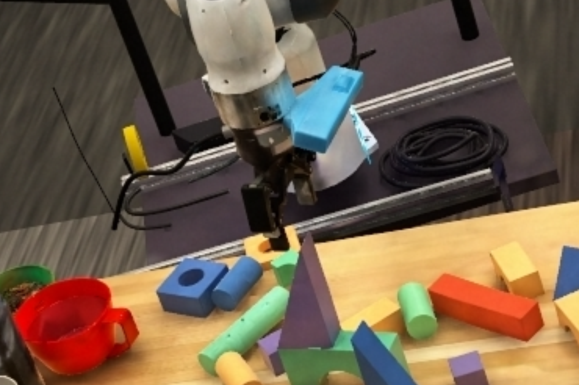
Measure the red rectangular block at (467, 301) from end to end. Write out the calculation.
Real size ≈ 15.8 cm
Endpoints: (427, 289), (543, 325)
Size in the image = √((543 − 427)² + (325 − 289)²) = 121 px
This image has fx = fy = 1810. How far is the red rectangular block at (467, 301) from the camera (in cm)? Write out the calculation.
Depth = focal length × real size ÷ size in the image = 1810 × 15.8 ÷ 121 = 236.3 cm
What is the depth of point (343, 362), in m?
2.209
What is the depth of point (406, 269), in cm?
241.5
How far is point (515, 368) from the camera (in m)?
2.185
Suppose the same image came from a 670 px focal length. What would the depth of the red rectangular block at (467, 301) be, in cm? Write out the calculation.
Depth = focal length × real size ÷ size in the image = 670 × 15.8 ÷ 121 = 87.5 cm
